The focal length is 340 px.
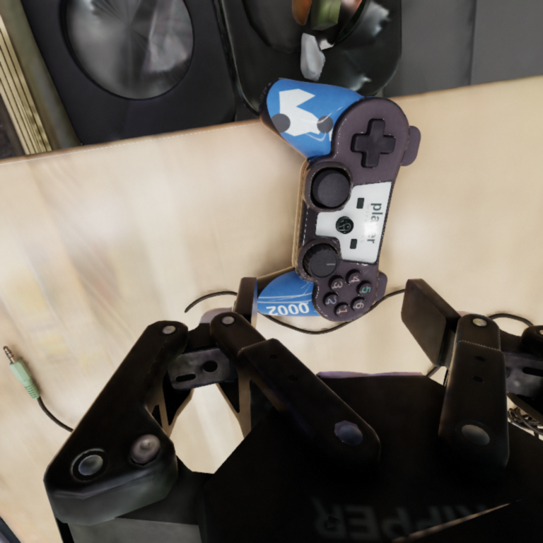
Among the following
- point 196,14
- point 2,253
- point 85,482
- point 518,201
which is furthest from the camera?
point 196,14

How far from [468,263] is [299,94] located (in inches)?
7.88

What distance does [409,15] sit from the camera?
1057mm

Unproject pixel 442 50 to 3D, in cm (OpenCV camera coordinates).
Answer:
(55.6, -71.6, 111.0)

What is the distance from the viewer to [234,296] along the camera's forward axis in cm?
26.8

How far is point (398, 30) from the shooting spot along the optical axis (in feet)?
1.997

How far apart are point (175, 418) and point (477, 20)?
1.467 meters

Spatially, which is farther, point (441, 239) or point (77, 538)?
point (441, 239)

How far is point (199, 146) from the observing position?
0.725 ft

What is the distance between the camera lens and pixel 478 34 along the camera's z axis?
1.107 m

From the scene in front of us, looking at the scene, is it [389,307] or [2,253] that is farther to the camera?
[389,307]

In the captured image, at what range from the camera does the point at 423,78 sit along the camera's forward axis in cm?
113.5

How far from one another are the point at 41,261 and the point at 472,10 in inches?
55.58

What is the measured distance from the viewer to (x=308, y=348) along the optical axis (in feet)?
0.977

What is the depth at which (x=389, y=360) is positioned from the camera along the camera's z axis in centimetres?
31.6

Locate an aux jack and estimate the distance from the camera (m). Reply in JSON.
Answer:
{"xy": [17, 370], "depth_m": 0.258}

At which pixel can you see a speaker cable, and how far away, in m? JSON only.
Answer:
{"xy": [403, 291], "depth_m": 0.282}

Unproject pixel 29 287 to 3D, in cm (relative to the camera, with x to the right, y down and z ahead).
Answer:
(-17.2, 1.1, 24.3)

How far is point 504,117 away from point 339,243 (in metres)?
0.155
